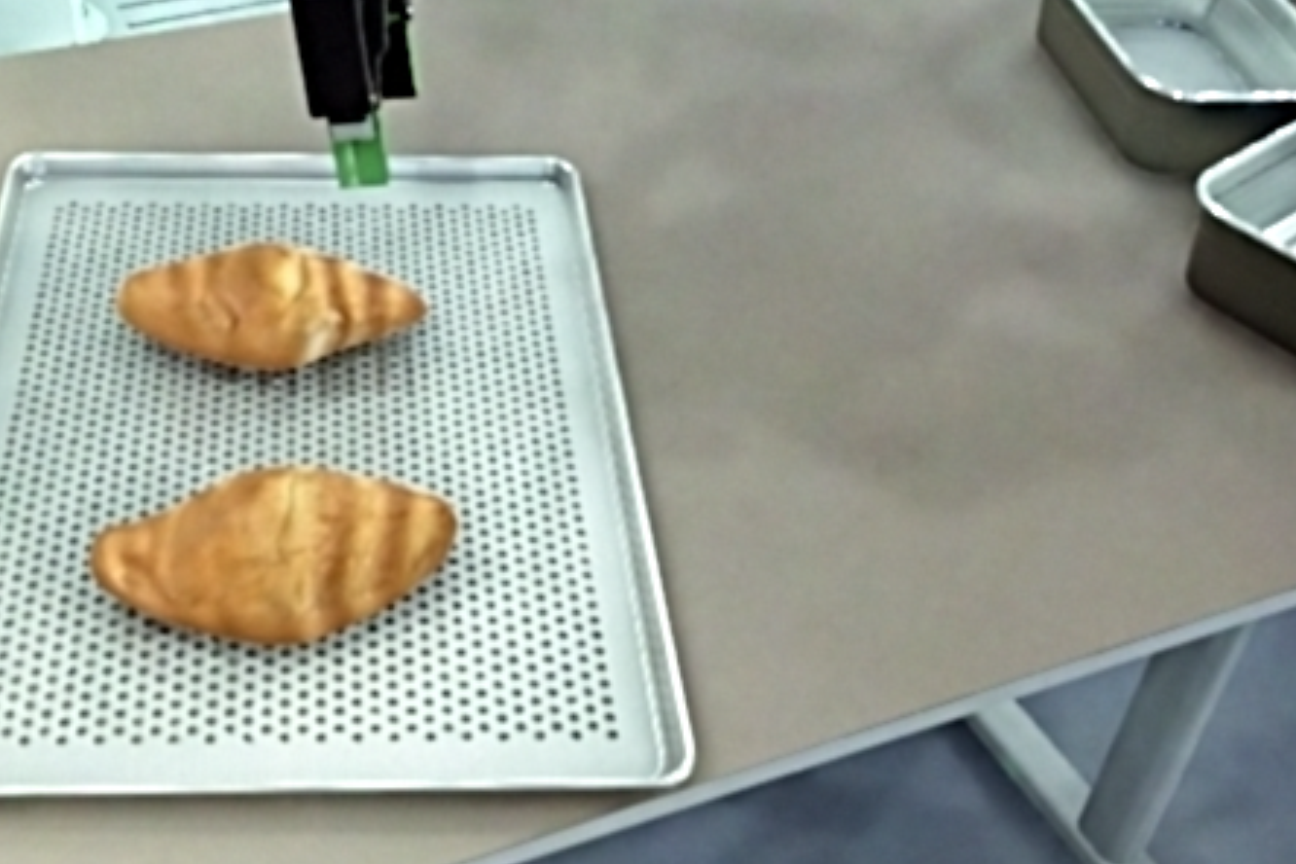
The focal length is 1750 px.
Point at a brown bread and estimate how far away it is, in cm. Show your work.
Location: (226, 307)
Edges: (114, 306), (429, 306)
Size in the image = 429 - 114 = 315 px
Actual size ≈ 14.9 cm
Distance = focal length * actual size / size in the image = 1750 * 14.9 / 315 = 82.8 cm
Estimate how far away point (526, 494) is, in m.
0.772
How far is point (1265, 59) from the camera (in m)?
1.053
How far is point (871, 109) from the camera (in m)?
1.041
